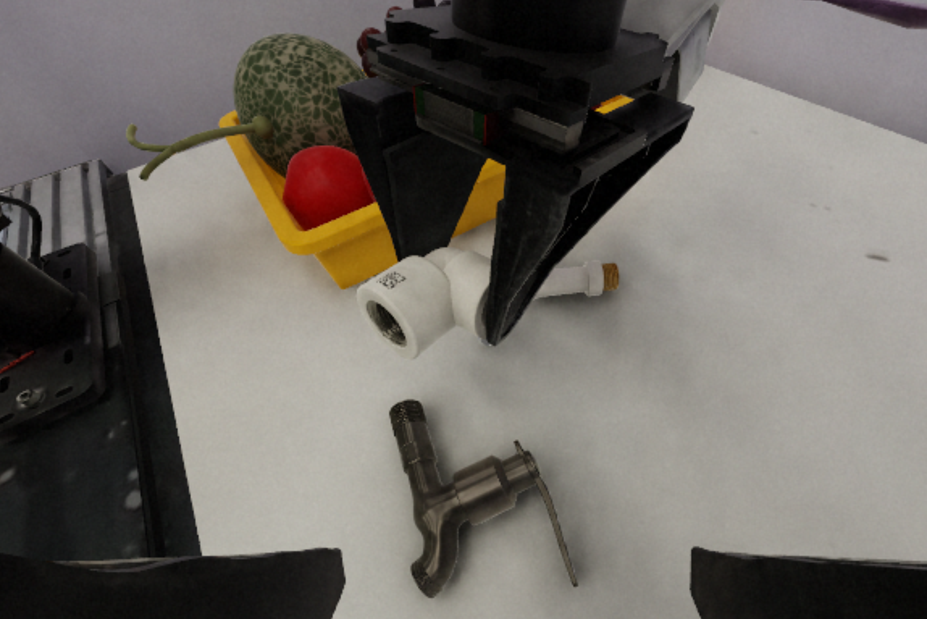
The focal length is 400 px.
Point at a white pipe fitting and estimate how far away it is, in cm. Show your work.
Position in the image: (436, 294)
Endpoints: (416, 255), (440, 339)
Size in pixels = √((440 − 416)² + (339 − 255)²) = 87 px
Real size ≈ 3.6 cm
Depth = focal length × real size / size in pixels = 400 × 3.6 / 87 = 16.6 cm
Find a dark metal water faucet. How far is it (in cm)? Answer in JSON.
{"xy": [496, 485], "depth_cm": 19.9}
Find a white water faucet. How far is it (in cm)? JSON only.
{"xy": [595, 270], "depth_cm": 28.9}
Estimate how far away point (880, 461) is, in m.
0.225
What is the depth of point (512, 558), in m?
0.209
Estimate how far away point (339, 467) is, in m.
0.243
